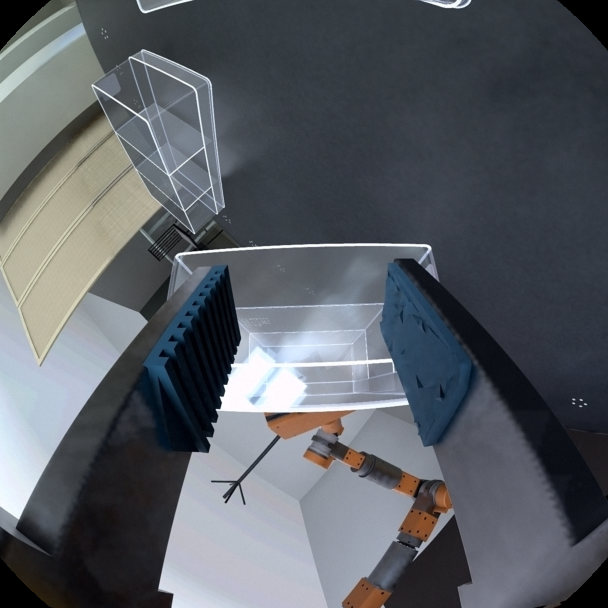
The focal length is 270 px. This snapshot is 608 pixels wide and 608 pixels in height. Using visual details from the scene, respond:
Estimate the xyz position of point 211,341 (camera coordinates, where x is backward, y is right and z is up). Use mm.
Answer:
(-58, -21, -8)

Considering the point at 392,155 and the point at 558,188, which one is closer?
the point at 558,188

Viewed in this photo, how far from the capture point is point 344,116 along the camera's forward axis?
0.112 meters

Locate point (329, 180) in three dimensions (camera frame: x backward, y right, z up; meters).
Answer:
(-0.164, 0.017, 0.080)

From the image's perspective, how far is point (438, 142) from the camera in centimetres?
9.2

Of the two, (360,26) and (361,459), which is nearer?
(360,26)

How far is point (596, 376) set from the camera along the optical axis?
0.331 feet

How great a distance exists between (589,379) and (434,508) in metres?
0.523

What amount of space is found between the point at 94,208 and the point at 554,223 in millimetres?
1952

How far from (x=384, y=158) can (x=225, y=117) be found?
0.130 meters

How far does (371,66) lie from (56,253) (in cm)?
197.5

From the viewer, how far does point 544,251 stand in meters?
0.090

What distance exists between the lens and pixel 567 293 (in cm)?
9.2

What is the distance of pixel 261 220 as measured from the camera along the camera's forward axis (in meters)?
0.296

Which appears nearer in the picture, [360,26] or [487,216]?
[360,26]

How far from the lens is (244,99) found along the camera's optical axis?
0.460 feet

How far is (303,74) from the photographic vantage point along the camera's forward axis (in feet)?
0.332
